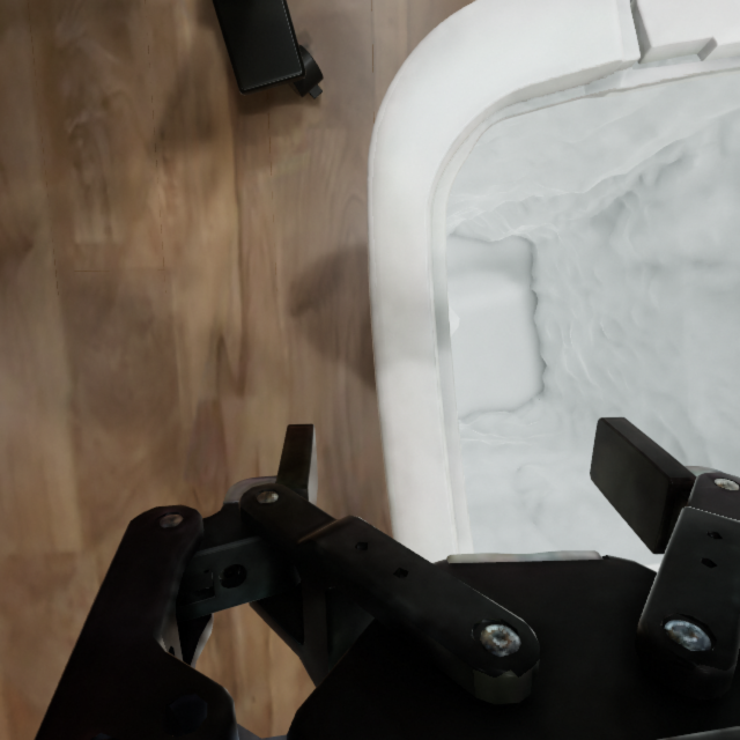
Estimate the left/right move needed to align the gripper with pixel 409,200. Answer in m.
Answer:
Left: 0.007 meters.
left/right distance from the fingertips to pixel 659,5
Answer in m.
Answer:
Right: 0.090 meters.
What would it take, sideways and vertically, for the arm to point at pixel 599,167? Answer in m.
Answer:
Right: 0.162 meters, up: 0.092 meters.
